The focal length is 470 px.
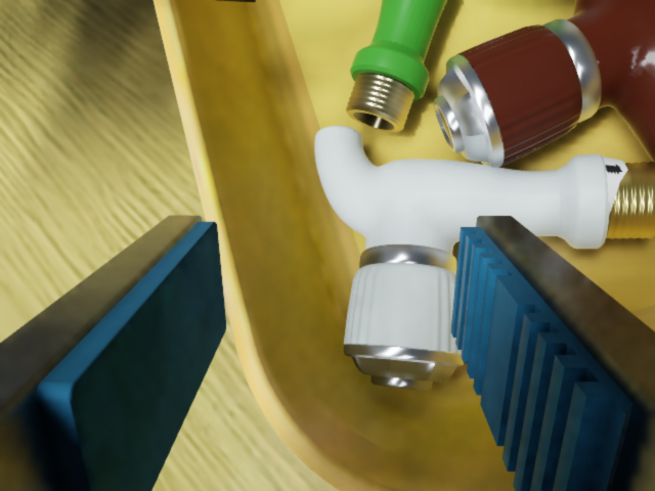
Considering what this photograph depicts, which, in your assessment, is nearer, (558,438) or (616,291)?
(558,438)

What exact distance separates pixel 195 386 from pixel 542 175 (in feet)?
0.356

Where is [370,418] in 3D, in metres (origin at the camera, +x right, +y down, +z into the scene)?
(0.012, 0.046, 0.126)

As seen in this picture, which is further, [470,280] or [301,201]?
[301,201]

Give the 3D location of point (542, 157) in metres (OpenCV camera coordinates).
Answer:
(0.069, -0.028, 0.151)

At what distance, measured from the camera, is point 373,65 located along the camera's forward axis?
14.9 centimetres

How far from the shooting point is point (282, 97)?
0.187 metres

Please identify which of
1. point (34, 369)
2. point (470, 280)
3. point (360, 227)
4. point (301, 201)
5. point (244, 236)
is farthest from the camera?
point (301, 201)

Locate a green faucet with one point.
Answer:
(402, 53)

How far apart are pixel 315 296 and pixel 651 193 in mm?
97

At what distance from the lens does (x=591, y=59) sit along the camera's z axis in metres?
0.122

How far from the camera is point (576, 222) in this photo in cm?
12.4

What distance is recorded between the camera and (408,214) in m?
0.137

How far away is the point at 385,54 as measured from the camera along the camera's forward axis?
148 millimetres

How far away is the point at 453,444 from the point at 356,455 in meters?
0.026

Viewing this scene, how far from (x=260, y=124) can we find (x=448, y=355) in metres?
0.099

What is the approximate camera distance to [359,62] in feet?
0.500

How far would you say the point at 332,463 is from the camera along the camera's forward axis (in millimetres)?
103
